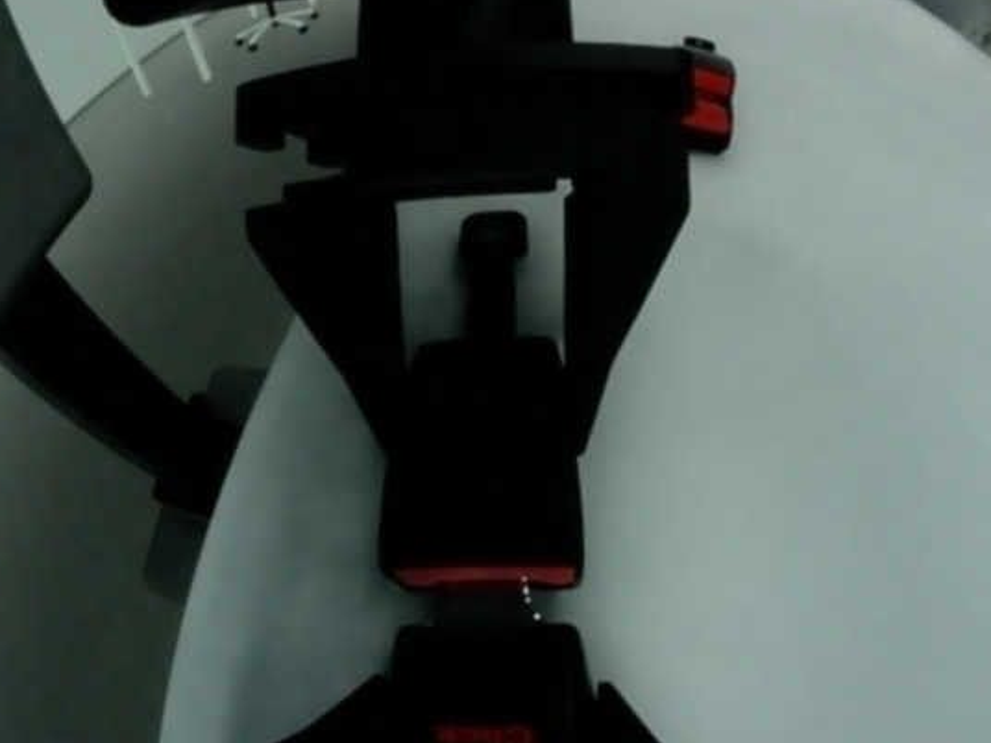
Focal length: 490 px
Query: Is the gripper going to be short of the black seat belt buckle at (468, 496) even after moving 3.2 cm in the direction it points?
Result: No.
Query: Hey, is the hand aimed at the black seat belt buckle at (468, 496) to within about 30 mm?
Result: No.
